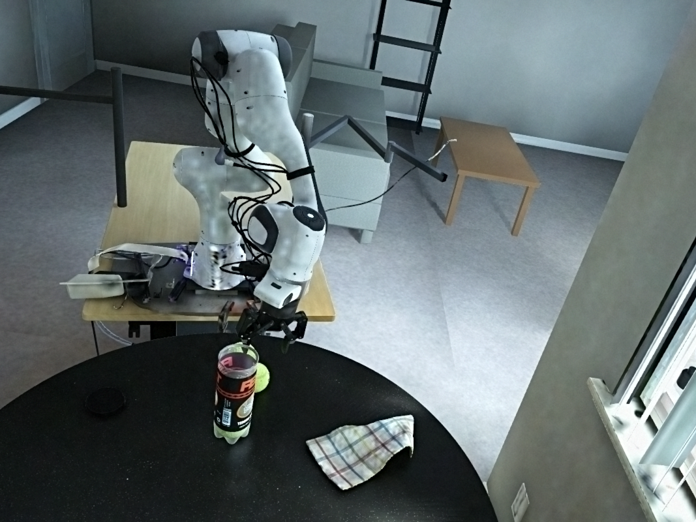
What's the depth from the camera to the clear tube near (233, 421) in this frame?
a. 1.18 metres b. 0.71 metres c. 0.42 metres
a
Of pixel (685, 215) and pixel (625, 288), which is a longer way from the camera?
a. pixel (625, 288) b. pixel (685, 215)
a
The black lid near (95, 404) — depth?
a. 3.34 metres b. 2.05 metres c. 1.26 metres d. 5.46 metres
c
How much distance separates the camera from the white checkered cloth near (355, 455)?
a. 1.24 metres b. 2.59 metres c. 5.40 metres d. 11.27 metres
a
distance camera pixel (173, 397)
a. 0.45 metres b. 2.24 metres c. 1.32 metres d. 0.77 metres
c
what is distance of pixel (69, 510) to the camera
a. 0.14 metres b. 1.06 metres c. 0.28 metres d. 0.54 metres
b
